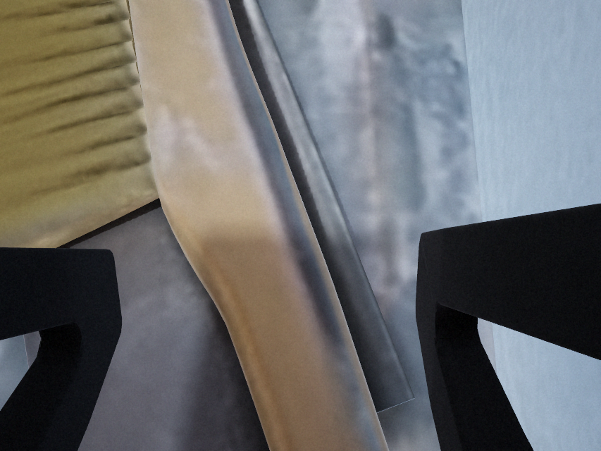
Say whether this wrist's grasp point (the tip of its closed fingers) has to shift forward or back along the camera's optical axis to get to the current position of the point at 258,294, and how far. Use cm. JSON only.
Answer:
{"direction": "forward", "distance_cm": 4.6}

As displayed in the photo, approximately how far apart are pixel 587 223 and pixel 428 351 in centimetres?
4.7

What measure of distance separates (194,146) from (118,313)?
2.73 inches

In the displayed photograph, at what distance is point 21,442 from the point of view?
0.068 metres

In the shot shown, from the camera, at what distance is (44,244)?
154 millimetres

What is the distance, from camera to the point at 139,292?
0.157 meters

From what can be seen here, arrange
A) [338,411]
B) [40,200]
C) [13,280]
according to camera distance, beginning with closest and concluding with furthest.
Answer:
[13,280] < [338,411] < [40,200]

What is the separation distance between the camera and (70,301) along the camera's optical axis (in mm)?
74

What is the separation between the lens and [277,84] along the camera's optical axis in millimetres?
182

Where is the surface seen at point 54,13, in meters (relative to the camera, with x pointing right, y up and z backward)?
(-0.075, 0.065, -0.174)

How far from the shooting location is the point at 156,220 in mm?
165

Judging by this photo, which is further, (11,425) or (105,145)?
(105,145)

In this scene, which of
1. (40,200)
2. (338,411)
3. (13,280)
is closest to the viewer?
(13,280)

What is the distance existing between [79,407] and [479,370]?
5.4 centimetres

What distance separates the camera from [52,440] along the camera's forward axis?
71 millimetres

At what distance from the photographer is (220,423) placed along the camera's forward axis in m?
0.143

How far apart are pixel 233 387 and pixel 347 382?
0.034 m

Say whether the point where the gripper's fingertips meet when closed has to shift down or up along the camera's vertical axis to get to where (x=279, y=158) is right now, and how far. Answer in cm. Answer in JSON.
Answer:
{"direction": "up", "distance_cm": 2.7}

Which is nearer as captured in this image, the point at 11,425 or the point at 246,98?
the point at 11,425

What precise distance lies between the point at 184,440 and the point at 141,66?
0.103 m

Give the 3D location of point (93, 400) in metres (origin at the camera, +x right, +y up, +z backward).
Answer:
(-0.030, -0.025, -0.082)

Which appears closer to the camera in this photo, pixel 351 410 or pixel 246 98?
pixel 351 410

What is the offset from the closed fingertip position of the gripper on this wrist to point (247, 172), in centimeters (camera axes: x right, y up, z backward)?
(-0.8, 2.3, -5.8)

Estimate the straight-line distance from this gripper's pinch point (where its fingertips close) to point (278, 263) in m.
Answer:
0.048

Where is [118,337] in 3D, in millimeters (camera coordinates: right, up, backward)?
(-30, -18, -91)

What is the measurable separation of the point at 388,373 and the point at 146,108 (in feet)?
0.323

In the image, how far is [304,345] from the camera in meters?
0.131
